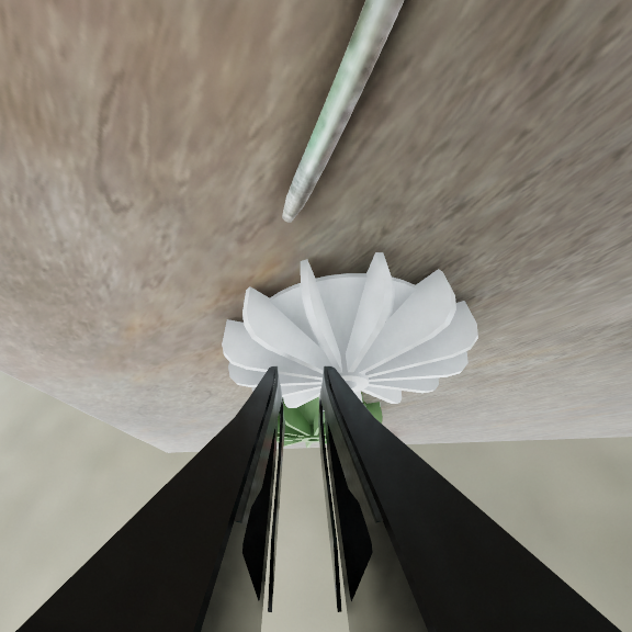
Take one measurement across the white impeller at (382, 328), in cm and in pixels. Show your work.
Actual size ≈ 9.6 cm
Opposite edges: (223, 335), (477, 324)
Size in the image = sqrt((477 - 223)^2 + (335 - 324)^2) = 254 px
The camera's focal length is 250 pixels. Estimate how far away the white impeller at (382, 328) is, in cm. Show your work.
Distance = focal length * actual size / size in the image = 250 * 9.6 / 254 = 9.4 cm
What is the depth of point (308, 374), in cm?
10.2
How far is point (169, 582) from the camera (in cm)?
2.9
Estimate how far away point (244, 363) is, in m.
0.096
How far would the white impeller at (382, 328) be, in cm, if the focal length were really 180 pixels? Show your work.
Distance = focal length * actual size / size in the image = 180 * 9.6 / 254 = 6.8 cm
